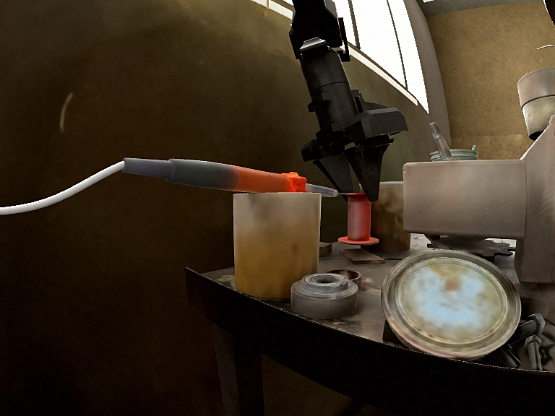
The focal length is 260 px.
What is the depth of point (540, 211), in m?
0.106
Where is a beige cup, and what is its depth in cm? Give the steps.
Pixel: (260, 255)
Endpoints: (277, 193), (277, 298)
Span in the image = 298 - 193 = 105 px
Physical span ≈ 8.4 cm
Distance = focal length · physical span / span in the image = 260 · 8.4 / 105 = 20.8 cm
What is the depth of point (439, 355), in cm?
8.4
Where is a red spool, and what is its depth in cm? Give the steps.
Pixel: (361, 214)
Endpoints: (358, 193), (358, 245)
Span in the image = 245 - 193 = 52 px
Physical span ≈ 6.5 cm
Distance = focal length · physical span / span in the image = 260 · 6.5 / 52 = 32.5 cm
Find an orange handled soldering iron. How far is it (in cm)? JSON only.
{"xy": [176, 167], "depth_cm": 13.7}
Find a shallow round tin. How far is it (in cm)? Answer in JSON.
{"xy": [423, 286], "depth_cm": 13.2}
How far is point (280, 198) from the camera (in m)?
0.194
